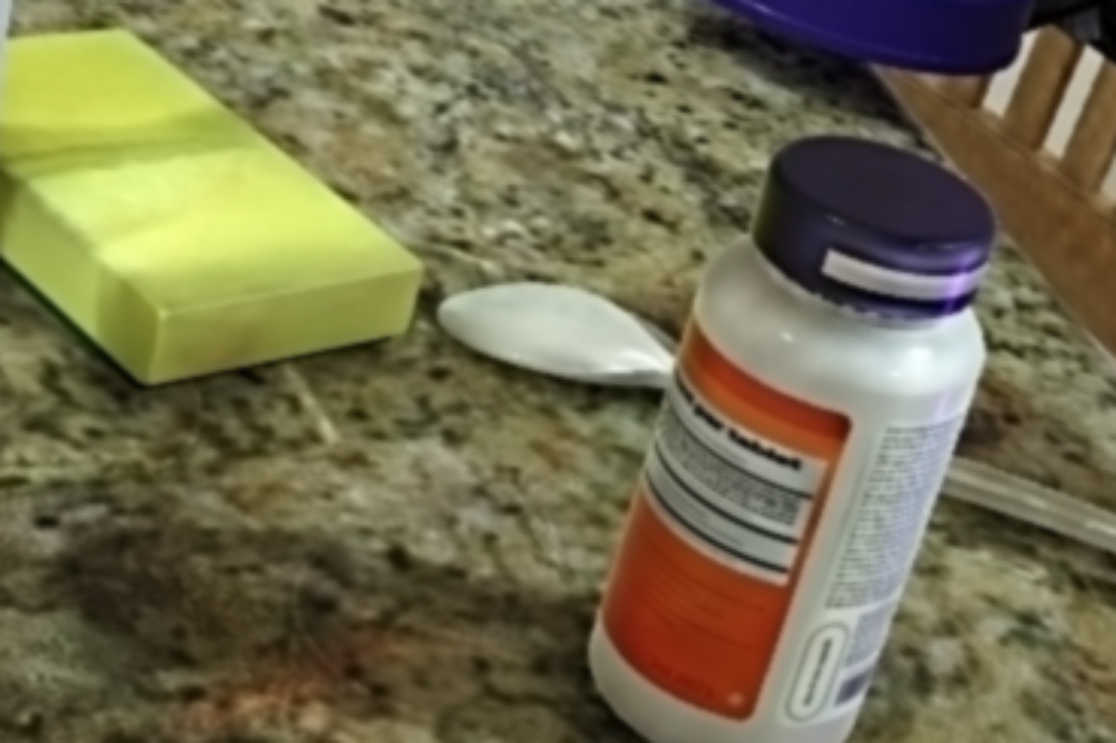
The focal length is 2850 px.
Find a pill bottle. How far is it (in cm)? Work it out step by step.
Pixel: (799, 456)
Edges: (643, 471), (912, 561)
Span in pixels = sqrt((912 - 643)^2 + (561 - 471)^2) = 284 px
Physical span: about 4.9 cm
Distance = focal length * physical span / span in pixels = 2850 * 4.9 / 284 = 49.2 cm
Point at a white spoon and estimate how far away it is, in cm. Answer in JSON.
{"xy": [526, 316], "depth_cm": 60.6}
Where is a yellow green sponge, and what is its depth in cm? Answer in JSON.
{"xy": [268, 247], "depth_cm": 57.9}
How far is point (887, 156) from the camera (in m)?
0.487
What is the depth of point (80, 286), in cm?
56.1
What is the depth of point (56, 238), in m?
0.565
